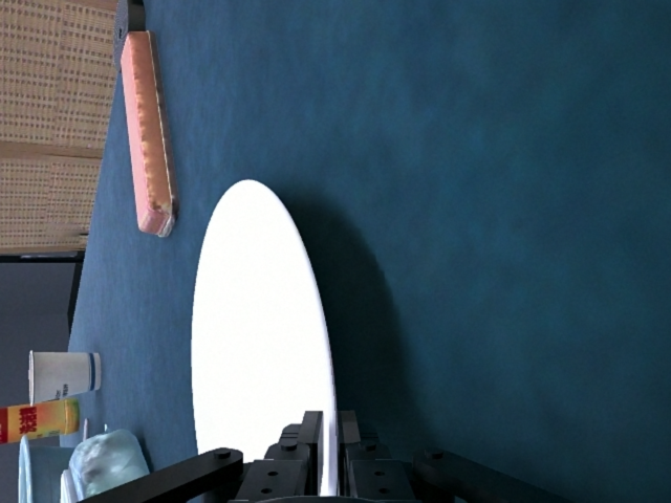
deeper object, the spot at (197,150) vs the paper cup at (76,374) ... the paper cup at (76,374)
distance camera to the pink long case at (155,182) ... 441mm
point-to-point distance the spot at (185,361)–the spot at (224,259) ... 143mm
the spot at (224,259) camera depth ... 325mm
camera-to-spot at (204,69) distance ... 390mm
